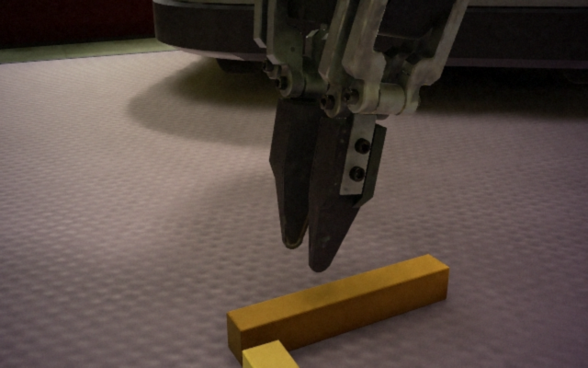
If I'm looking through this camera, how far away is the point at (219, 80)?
about 29.2 inches

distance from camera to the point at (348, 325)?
about 10.2 inches

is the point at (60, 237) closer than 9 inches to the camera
nope

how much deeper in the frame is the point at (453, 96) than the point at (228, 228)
about 12.0 inches

